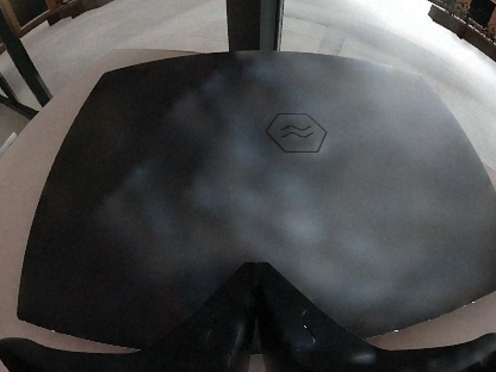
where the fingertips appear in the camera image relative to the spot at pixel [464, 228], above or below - below
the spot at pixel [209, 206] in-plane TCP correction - left 1 inch; up 1 inch
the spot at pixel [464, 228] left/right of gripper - right
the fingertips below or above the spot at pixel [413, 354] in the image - above
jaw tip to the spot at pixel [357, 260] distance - 2 inches
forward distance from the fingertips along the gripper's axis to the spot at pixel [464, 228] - 1 inch
